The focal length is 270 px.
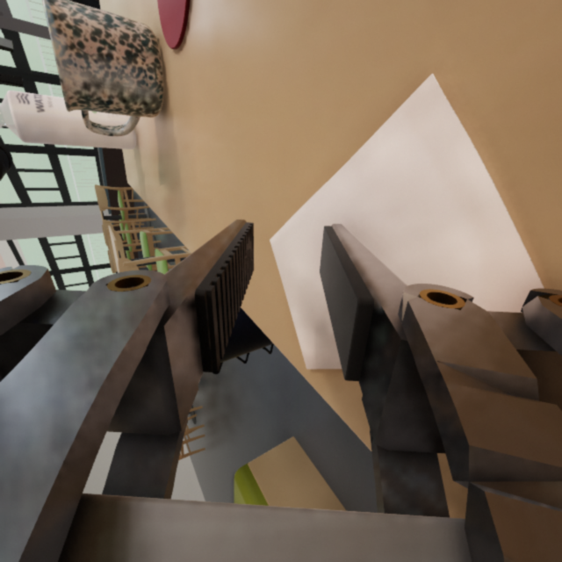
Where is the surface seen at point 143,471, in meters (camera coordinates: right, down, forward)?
(-0.021, 0.030, 0.043)

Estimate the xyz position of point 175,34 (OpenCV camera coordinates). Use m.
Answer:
(-0.086, -0.201, 0.223)

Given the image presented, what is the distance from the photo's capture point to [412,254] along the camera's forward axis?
8.8cm

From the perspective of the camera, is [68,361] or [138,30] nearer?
[68,361]

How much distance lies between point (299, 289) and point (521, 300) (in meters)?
0.092

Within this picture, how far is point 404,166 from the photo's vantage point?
0.084 meters

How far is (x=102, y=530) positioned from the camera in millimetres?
18

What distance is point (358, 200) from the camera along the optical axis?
0.101m

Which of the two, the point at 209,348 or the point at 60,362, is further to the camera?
the point at 209,348

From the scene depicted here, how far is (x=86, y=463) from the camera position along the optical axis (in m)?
0.020

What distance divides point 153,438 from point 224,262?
0.125 ft

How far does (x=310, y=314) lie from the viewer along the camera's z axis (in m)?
0.140

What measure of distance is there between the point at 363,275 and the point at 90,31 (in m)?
0.332

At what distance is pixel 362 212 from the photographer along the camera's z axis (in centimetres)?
10.1

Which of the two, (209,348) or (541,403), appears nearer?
(541,403)

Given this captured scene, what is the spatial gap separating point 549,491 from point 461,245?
0.070 meters

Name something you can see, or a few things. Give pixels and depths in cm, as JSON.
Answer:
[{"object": "red round coaster", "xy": [170, 19], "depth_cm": 22.5}]

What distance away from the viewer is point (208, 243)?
77mm
